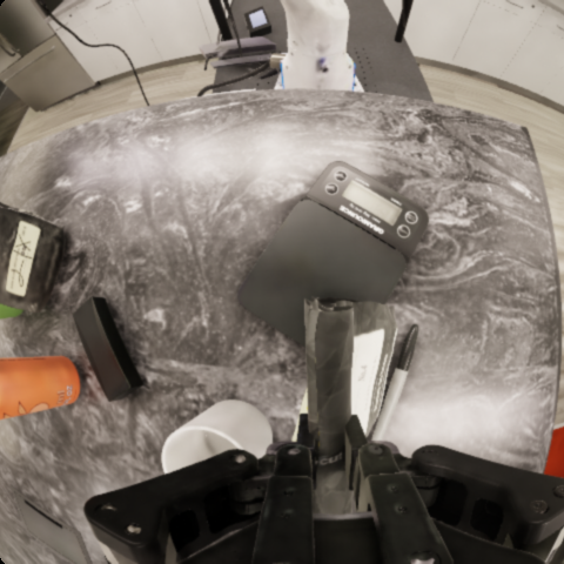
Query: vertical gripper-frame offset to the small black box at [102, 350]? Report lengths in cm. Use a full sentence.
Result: In the wrist view, the vertical jog that puts the tool tip in line with the small black box at [102, 350] is 0.6 centimetres up.
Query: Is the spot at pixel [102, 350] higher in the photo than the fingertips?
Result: Yes.
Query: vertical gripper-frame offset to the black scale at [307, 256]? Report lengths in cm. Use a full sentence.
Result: In the wrist view, the vertical jog that puts the tool tip in line with the black scale at [307, 256] is 10.9 centimetres up.
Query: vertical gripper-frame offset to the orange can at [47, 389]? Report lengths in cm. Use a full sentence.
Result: In the wrist view, the vertical jog that puts the tool tip in line with the orange can at [47, 389] is 4.2 centimetres down.
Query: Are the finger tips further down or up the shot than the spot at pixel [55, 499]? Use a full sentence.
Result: In the shot, the finger tips appear further up.
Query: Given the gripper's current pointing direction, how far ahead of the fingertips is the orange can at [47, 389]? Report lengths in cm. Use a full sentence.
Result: In the pointing direction, the distance still to close between the jaws and the orange can at [47, 389] is 8.3 centimetres.
